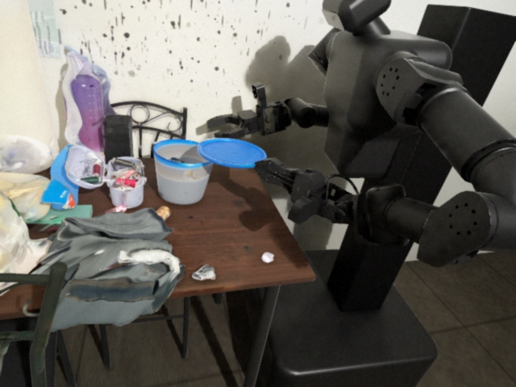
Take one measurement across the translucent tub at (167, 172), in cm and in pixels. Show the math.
Real span: about 14.8 cm
Edge pixels: (156, 172), (210, 172)
Span in pixels = 210 - 156 = 54 px
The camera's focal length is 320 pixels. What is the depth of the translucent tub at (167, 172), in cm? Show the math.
Distance = focal length * real span / span in pixels = 320 * 14.8 / 54 = 87.7 cm
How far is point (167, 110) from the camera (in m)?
1.141
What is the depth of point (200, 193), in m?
0.946
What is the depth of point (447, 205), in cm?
45.4
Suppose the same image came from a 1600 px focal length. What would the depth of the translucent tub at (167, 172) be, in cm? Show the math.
Distance = focal length * real span / span in pixels = 1600 * 14.8 / 54 = 438.5 cm
